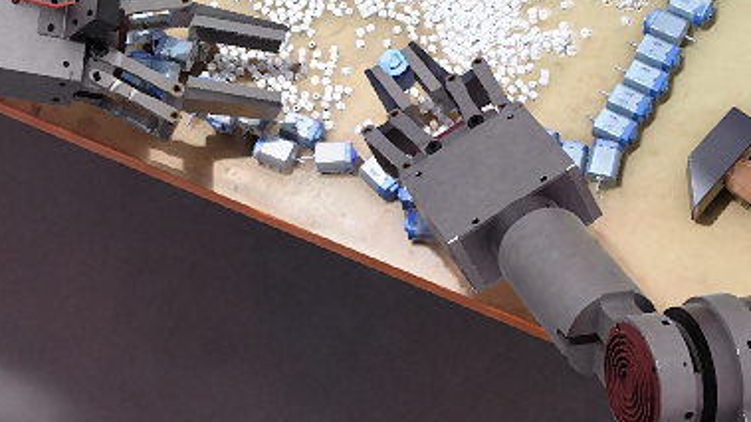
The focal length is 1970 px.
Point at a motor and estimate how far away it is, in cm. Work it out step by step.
Position in the image: (391, 60)
Endpoints: (384, 53), (413, 82)
Apparent size = sqrt((413 - 384)^2 + (82 - 53)^2) = 41 px
Real size: about 2.7 cm
Depth = focal length * real size / apparent size = 1970 * 2.7 / 41 = 129.7 cm
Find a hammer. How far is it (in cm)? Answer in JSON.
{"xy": [706, 173], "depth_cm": 121.4}
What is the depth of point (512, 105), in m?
1.118
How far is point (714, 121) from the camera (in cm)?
125.5
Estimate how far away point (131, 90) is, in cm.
122.2
